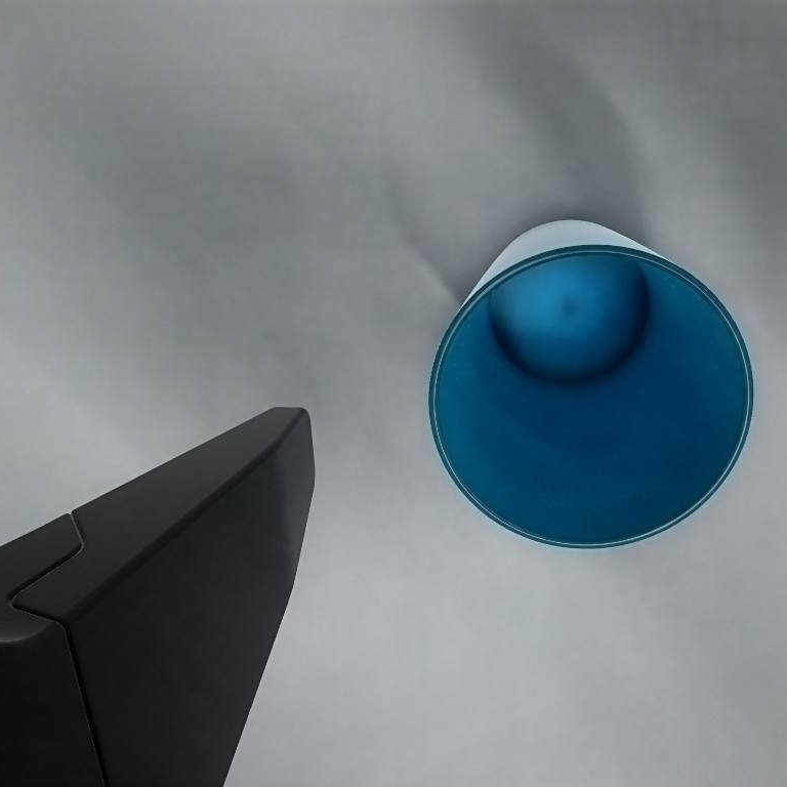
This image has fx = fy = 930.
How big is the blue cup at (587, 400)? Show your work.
Real size ≈ 4.1 cm
Opposite edges: (504, 527), (678, 265)
Apparent size = √((678 − 504)² + (527 − 265)²) = 315 px
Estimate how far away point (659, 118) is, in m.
0.157
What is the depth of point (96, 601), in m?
0.064
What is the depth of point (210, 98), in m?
0.158
